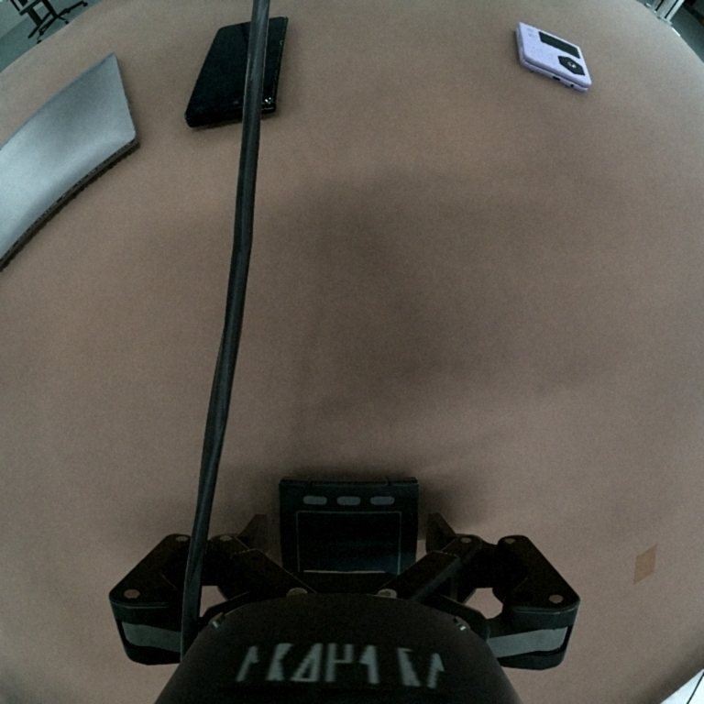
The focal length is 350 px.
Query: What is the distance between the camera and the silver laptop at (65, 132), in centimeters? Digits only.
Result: 20.4
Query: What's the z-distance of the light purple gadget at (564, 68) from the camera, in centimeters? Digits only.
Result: 20.8
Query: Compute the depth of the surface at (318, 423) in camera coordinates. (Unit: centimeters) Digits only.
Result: 18.5
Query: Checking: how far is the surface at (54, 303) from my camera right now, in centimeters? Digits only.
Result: 19.6
